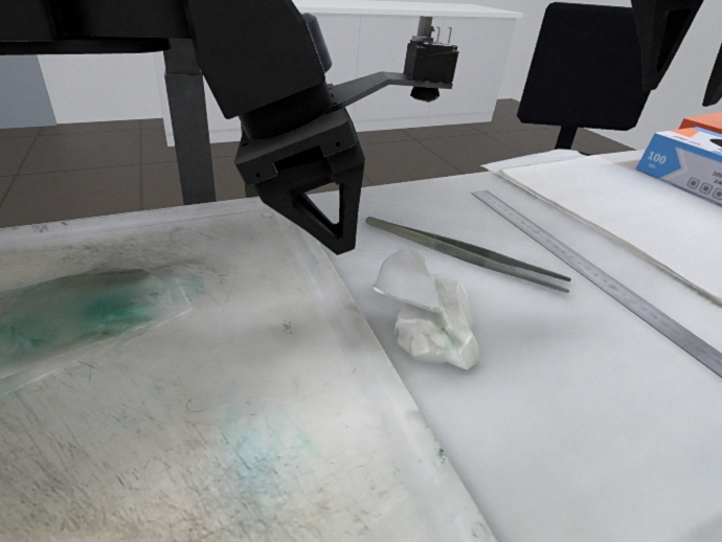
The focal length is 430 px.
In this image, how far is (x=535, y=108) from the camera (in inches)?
58.37

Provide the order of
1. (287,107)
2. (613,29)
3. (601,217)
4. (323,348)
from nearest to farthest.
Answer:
(287,107)
(323,348)
(601,217)
(613,29)

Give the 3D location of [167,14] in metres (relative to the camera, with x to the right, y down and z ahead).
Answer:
(-0.092, -0.123, 0.191)

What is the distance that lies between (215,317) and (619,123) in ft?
5.441

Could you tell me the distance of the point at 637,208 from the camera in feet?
1.756

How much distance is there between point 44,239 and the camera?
0.384 meters

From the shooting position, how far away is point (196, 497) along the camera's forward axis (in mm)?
228

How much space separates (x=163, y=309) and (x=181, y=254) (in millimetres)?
73

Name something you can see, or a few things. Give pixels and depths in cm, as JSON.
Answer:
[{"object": "steel ruler", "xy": [695, 343], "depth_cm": 36.1}, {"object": "green stained sheet", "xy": [68, 310], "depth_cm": 31.6}, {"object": "long steel tweezers", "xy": [487, 261], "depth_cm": 41.4}, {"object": "office chair", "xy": [579, 84], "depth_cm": 143.1}]

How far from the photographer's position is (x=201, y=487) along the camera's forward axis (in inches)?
9.14

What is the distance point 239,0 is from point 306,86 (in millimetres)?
49

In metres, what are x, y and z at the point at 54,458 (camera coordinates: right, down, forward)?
(-0.163, 0.098, 0.235)

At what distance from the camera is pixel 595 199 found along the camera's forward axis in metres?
0.546

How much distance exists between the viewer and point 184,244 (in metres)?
0.396

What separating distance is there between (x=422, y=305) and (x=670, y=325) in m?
0.224

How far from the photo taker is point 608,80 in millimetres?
1422

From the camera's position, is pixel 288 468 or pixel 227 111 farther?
pixel 288 468

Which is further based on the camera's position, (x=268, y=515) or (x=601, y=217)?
(x=601, y=217)
